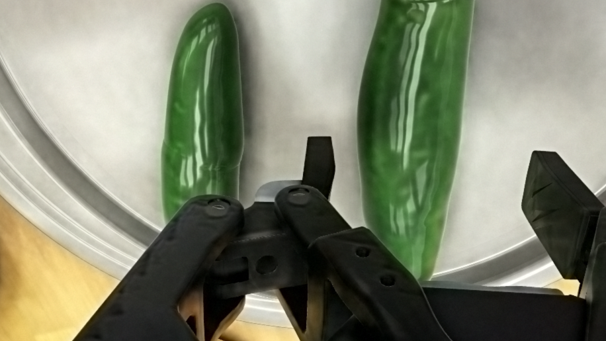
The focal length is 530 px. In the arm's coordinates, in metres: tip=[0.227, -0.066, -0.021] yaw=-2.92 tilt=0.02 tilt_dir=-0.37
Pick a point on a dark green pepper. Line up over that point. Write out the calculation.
Dark green pepper: pixel (190, 128)
Where the gripper would land: (419, 147)
Error right in the picture ≈ -0.084 m
Error up in the picture ≈ -0.003 m
Picture right, in the arm's axes = (cos(yaw), sin(yaw)) = (cos(-2.92), sin(-2.92)) = (-0.976, -0.220)
Picture up, in the arm's axes = (-sin(yaw), cos(yaw)) = (0.220, -0.976)
Move = error right * picture right + error up * picture up = -0.084 * (-0.976, -0.220) + (-0.003) * (0.220, -0.976) = (0.081, 0.021) m
Target = tip + move = (0.227, -0.066) + (0.081, 0.021) = (0.308, -0.045) m
Length of the move = sqrt(0.081^2 + 0.021^2) = 0.084 m
Lined up to begin with (within 0.02 m)? 0.084 >= 0.02, so no
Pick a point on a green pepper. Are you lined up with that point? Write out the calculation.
Green pepper: pixel (394, 93)
Where the gripper would land: (419, 147)
Error right in the picture ≈ -0.010 m
Error up in the picture ≈ 0.019 m
Picture right, in the arm's axes = (cos(yaw), sin(yaw)) = (cos(-2.92), sin(-2.92)) = (-0.976, -0.220)
Picture up, in the arm's axes = (-sin(yaw), cos(yaw)) = (0.220, -0.976)
Move = error right * picture right + error up * picture up = -0.010 * (-0.976, -0.220) + 0.019 * (0.220, -0.976) = (0.014, -0.016) m
Target = tip + move = (0.227, -0.066) + (0.014, -0.016) = (0.241, -0.082) m
Length of the move = sqrt(0.014^2 + (-0.016)^2) = 0.021 m
Lined up (within 0.02 m)? 0.021 >= 0.02, so no
